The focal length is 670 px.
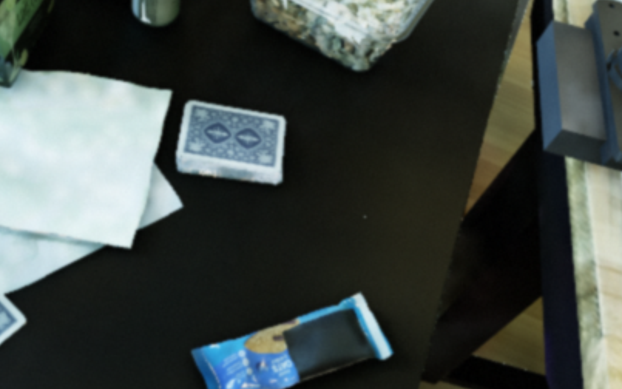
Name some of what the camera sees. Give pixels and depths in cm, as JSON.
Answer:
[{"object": "blue snack bar", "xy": [244, 360], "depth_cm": 47.6}, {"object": "white paper napkins", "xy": [82, 148], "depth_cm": 54.7}, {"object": "napkin", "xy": [17, 257], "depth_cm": 49.3}]

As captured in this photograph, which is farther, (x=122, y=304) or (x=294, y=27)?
(x=294, y=27)

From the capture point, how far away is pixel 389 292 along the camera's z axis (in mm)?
552

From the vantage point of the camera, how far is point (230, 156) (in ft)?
1.870

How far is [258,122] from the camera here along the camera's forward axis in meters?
0.597

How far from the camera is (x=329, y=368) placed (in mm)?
496

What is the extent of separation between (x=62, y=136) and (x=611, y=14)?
0.519m

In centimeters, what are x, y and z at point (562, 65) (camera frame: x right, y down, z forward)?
(22.7, -11.8, 62.6)

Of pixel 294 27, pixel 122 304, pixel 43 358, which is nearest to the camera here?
pixel 43 358

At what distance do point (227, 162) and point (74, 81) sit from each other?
0.526ft

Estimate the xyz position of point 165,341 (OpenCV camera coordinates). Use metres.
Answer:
(-0.105, 0.107, 0.488)

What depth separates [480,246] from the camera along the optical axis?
2.836 ft

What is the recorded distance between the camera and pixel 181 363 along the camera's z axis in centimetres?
48.2

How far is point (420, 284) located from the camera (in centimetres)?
56.2

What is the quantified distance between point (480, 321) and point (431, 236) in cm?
38.8

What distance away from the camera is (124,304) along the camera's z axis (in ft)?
1.624

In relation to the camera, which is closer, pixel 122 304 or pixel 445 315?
pixel 122 304

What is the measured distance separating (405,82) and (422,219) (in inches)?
6.32
